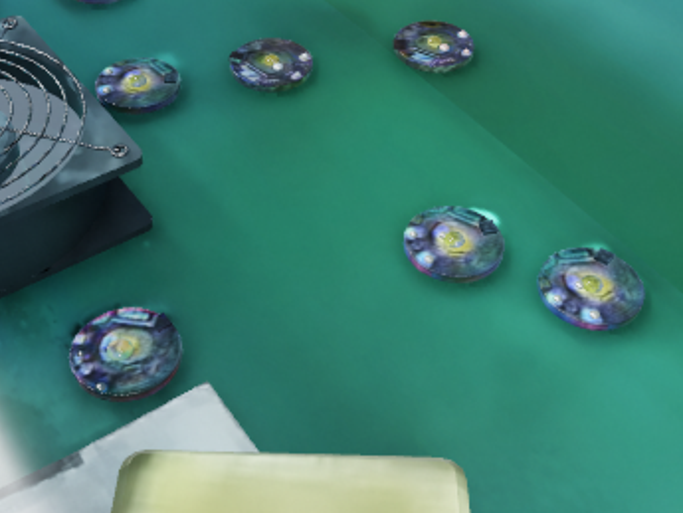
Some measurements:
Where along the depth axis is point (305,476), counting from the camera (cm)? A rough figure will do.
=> It's 15cm away.
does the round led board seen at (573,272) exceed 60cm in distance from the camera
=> no
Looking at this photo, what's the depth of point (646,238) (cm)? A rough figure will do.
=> I'd say 39cm.
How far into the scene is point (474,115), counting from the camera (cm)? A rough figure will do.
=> 44cm.
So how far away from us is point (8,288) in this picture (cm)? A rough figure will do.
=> About 36cm.
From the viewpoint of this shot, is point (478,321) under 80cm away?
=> yes
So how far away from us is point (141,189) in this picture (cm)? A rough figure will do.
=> I'd say 40cm.
